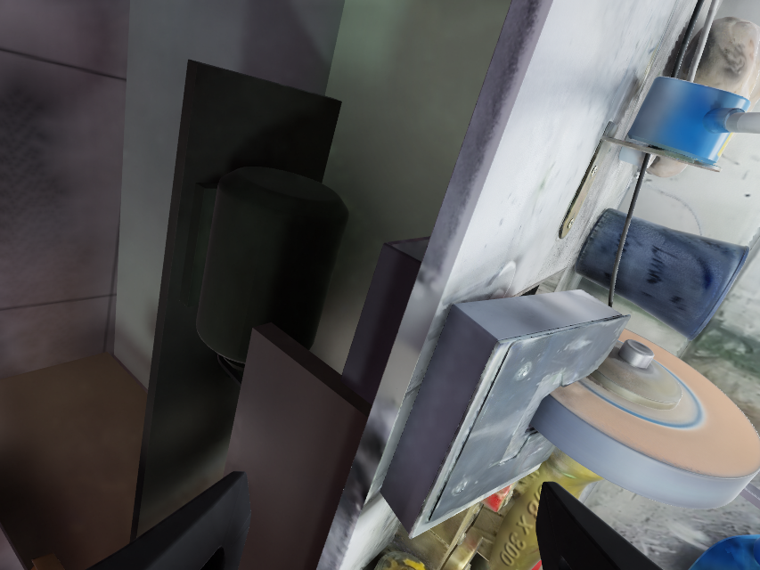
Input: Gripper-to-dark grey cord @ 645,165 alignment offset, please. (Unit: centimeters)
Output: Jog 15.6 cm to the right and 5.4 cm up.
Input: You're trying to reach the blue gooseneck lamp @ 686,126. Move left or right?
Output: My answer: right.
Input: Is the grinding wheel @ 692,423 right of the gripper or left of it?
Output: Easy: right.
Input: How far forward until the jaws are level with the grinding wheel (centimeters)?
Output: Looks like 12.0 cm.
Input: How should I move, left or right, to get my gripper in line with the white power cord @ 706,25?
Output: The white power cord @ 706,25? right.
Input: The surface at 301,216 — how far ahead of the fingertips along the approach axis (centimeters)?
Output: Something like 34.0 cm.
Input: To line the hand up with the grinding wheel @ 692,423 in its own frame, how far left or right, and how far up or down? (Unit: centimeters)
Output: To center the grinding wheel @ 692,423 on the tool axis, the gripper moves 15.2 cm to the right and 6.8 cm down.
